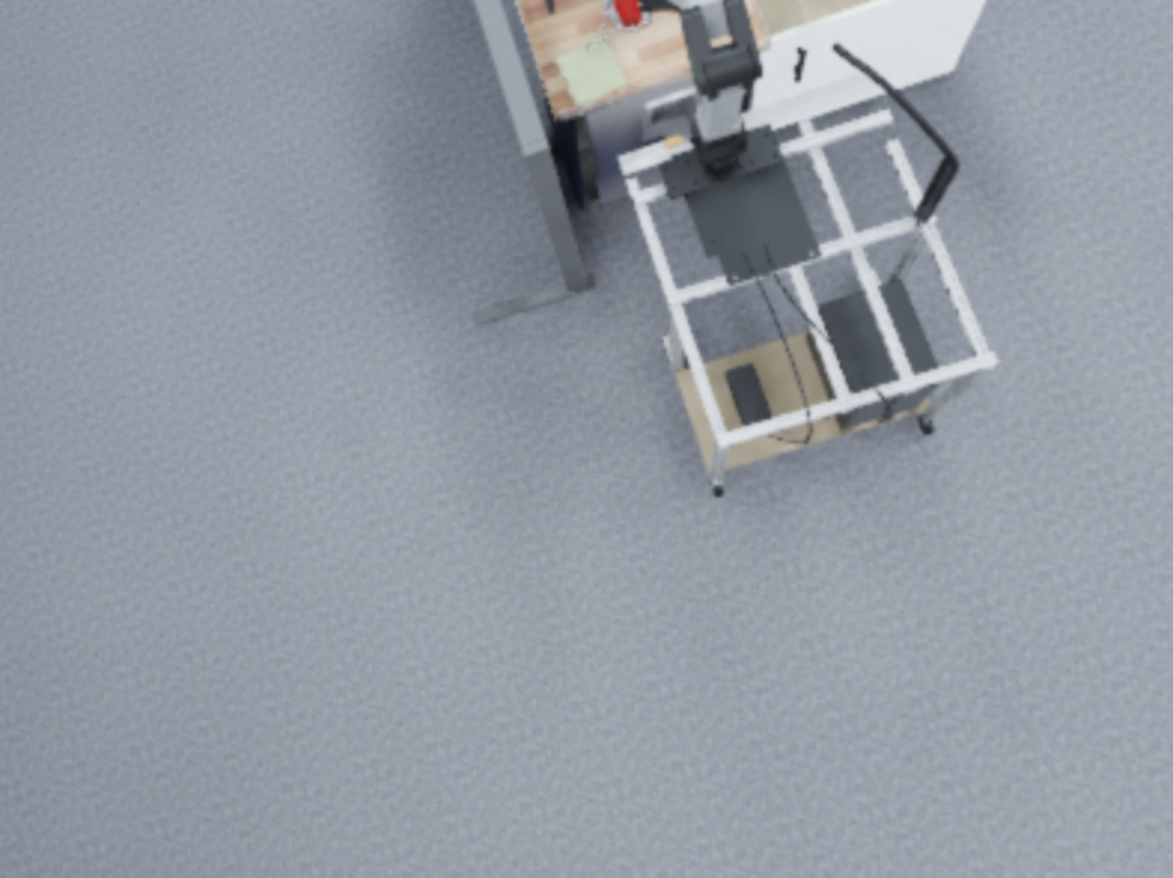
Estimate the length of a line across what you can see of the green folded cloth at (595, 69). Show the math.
True size: about 10.4 cm
Edges: (565, 83), (618, 60)
Size in pixels = sqrt((618 - 565)^2 + (83 - 60)^2) = 58 px
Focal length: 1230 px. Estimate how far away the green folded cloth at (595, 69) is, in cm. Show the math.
Depth = focal length * true size / size in pixels = 1230 * 10.4 / 58 = 220.6 cm
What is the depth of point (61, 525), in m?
2.87
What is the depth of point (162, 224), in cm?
301.9
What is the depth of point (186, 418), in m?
2.88
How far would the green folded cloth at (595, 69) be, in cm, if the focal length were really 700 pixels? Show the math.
Depth = focal length * true size / size in pixels = 700 * 10.4 / 58 = 125.5 cm
